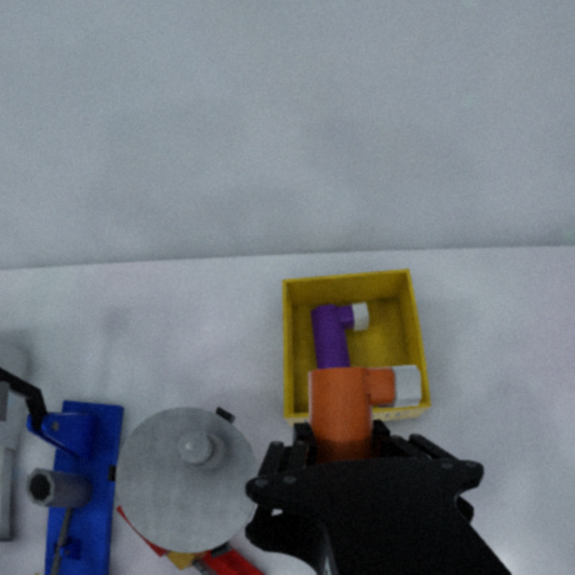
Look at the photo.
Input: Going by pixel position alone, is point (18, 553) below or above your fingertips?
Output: Point (18, 553) appears below the fingertips in the image.
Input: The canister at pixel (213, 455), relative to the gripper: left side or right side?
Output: Confirmed: left.
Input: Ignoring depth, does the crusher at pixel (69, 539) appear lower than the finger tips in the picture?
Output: Yes.
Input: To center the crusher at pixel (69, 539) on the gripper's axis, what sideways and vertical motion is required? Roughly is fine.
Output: Move 23 cm to the left and 18 cm down.
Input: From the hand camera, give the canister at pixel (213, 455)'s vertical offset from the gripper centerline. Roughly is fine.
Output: Target offset 2 cm down.
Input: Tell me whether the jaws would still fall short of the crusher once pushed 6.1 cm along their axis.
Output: Yes.
